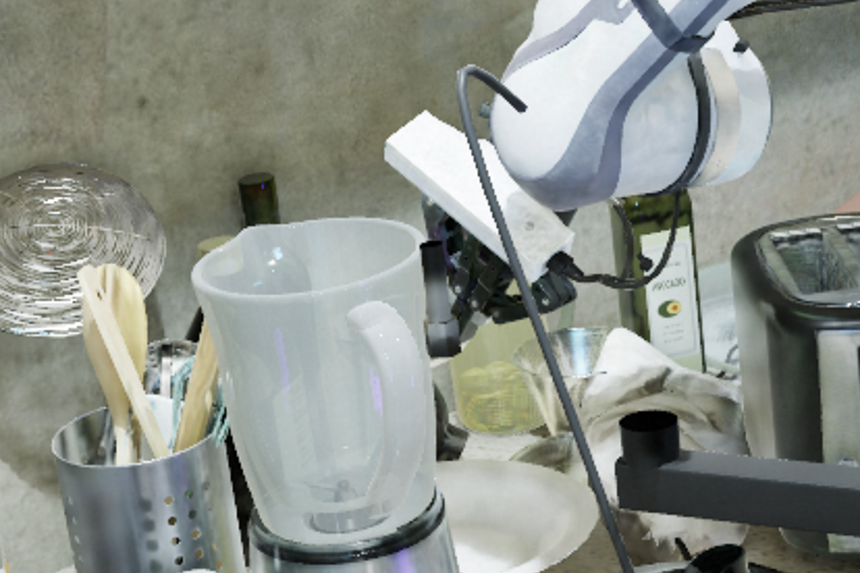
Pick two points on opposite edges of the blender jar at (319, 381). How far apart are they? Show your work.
Real size ≈ 12.9 cm
Edges: (222, 388), (431, 375)
Apparent size = √((431 - 222)² + (388 - 375)²) = 209 px
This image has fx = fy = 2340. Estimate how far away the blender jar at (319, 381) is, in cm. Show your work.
Distance from the camera = focal length × real size / apparent size = 2340 × 12.9 / 209 = 144.4 cm
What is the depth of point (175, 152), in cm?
184.6
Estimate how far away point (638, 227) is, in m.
1.901
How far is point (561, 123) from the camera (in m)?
1.345
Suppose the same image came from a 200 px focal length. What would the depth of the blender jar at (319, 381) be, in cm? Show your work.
Distance from the camera = focal length × real size / apparent size = 200 × 12.9 / 209 = 12.3 cm
